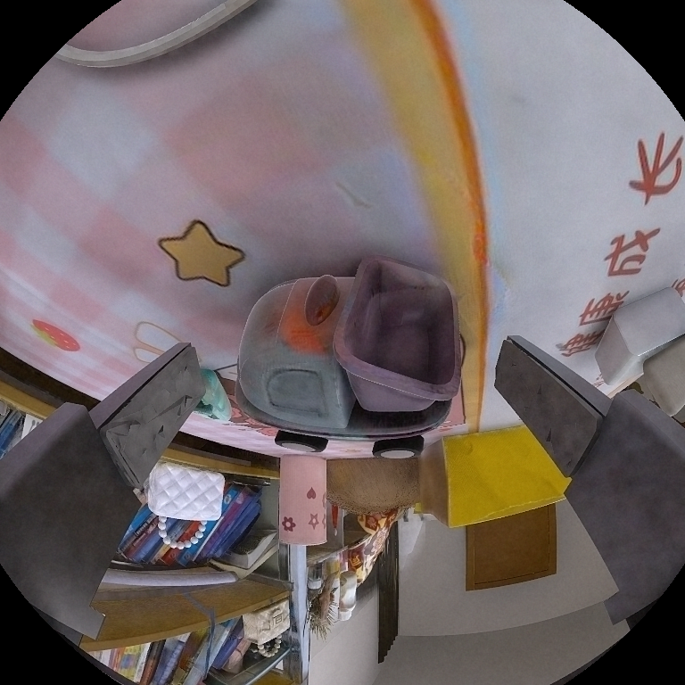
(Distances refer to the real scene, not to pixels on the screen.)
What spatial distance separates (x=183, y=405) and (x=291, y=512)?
0.431 metres

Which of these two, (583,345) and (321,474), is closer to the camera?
(583,345)

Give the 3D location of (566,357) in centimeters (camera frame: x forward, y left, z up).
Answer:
(13.0, -13.4, -0.9)

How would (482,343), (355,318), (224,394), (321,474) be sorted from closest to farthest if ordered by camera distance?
(355,318)
(482,343)
(224,394)
(321,474)

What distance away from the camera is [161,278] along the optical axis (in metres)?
0.075

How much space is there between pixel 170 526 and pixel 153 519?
1.94 inches

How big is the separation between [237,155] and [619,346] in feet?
0.520

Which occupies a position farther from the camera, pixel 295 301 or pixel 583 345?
pixel 583 345

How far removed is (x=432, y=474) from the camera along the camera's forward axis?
14.33 inches

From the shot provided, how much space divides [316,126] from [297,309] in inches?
1.52

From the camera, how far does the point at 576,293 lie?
3.17 inches

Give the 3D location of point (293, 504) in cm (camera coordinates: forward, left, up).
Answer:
(40.5, 8.0, -26.6)

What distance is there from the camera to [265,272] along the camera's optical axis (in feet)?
0.251

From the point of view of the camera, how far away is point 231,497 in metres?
0.471

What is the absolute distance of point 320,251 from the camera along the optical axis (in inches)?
2.76

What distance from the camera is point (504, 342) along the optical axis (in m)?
0.068

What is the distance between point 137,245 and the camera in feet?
0.204
